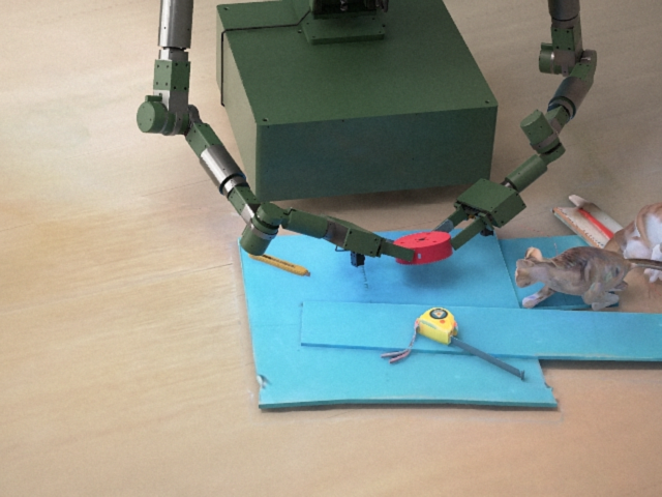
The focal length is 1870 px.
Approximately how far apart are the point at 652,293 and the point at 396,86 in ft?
2.24

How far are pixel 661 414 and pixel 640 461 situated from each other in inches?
5.56

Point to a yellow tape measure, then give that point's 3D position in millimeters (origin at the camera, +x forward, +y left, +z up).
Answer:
[440,326], at (3547, -208, -148)

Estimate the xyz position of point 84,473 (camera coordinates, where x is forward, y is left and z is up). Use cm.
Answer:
(327.3, 43.3, -39.5)

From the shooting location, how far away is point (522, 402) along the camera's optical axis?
3.44 meters

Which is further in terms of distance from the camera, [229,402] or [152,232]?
[152,232]

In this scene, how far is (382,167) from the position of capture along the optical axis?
389.1 cm

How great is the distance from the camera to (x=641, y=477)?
332.1 centimetres

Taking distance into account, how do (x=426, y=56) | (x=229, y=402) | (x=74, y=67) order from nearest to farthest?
(x=229, y=402) < (x=426, y=56) < (x=74, y=67)

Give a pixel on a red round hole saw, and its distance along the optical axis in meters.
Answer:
(434, 251), 3.656 meters

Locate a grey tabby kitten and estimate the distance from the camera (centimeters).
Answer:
[587, 268], 365.4 centimeters

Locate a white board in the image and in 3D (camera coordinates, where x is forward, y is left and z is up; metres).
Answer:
[589,222], at (3.934, -0.544, 0.056)

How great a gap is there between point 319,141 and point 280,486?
0.84 meters

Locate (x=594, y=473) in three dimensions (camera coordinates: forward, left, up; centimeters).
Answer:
(332.5, -46.9, -40.1)

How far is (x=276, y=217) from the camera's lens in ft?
11.65

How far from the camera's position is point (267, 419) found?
3407 mm

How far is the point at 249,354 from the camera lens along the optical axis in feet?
11.67

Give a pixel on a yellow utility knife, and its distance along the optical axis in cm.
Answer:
[278, 263], 374.5 cm

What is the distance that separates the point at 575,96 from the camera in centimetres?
386.6

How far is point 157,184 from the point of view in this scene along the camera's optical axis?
4.01m

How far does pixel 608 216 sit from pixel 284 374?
0.88 metres

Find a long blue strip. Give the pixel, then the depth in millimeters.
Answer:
(494, 335), 3585 millimeters

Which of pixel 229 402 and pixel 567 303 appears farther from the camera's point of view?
pixel 567 303
